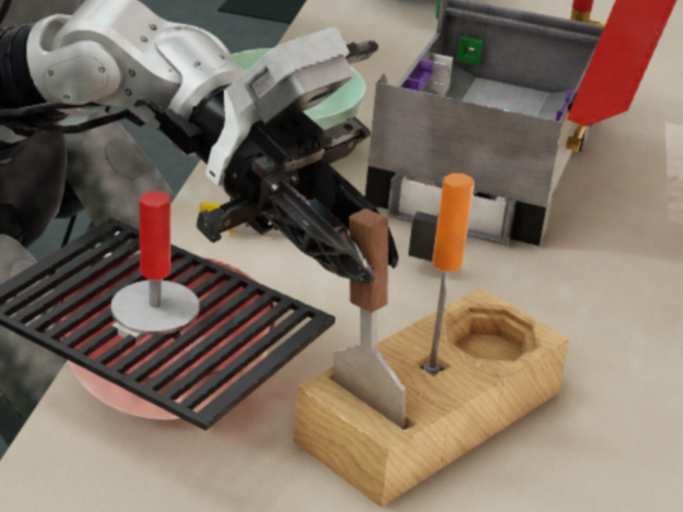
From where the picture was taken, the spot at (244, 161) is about 73.6 cm away.
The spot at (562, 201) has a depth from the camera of 106.7 cm.
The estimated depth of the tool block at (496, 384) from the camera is 79.5 cm.
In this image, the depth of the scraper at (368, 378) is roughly 76.4 cm.
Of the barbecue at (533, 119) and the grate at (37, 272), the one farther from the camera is the barbecue.
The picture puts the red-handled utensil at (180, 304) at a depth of 80.0 cm.
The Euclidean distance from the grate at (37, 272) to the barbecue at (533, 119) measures 36.2 cm.
